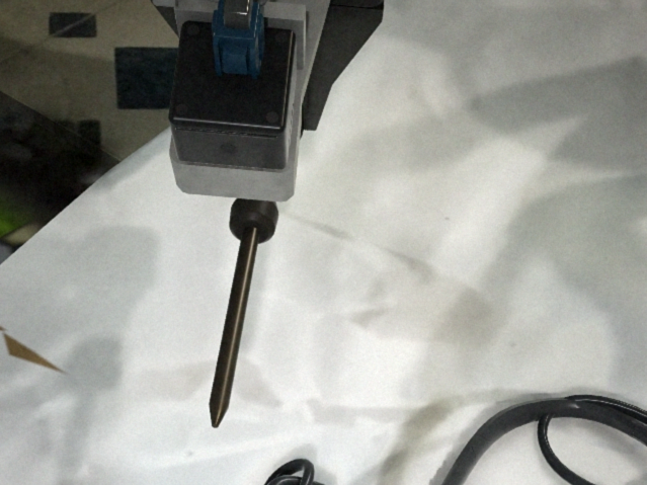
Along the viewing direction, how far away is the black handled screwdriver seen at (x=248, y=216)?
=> About 39.0 centimeters
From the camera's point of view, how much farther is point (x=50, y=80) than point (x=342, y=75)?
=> About 76.4 centimeters
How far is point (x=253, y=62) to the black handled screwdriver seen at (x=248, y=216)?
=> About 11.0 centimeters
